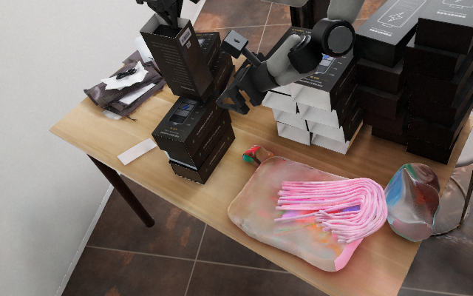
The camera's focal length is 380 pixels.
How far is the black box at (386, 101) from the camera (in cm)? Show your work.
Physical size ~ 12.0 cm
Edges: (356, 104), (408, 99)
Size in pixels = sqrt((408 - 356)**2 + (104 - 99)**2) = 52 px
Depth = focal length * physical size / size in pixels = 380 * 12.0 / 52 = 87.7 cm
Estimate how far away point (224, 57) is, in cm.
117.9
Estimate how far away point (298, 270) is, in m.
0.82
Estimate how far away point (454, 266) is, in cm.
144.1
